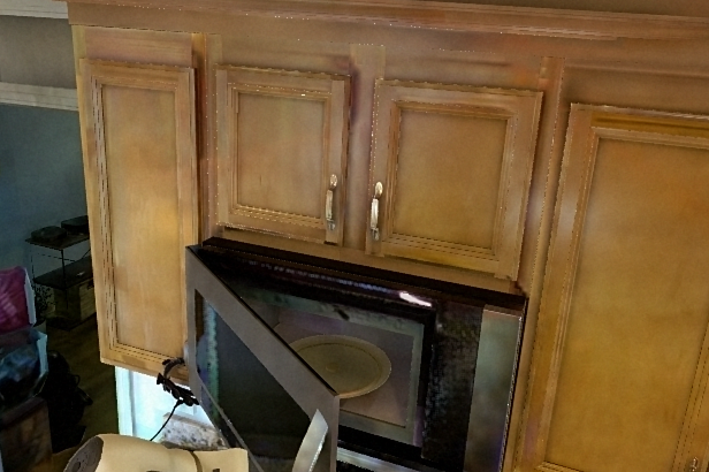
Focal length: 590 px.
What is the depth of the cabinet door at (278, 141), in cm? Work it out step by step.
Physical size ≈ 36.9 cm
Edges: (274, 234), (282, 70)
Size in the image = sqrt((282 - 274)^2 + (234 - 70)^2) = 164 px
Distance = focal length * physical size / size in the image = 590 * 36.9 / 164 = 132.8 cm
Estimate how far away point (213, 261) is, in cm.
134.2
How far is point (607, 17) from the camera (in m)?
1.00
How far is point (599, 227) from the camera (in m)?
1.11
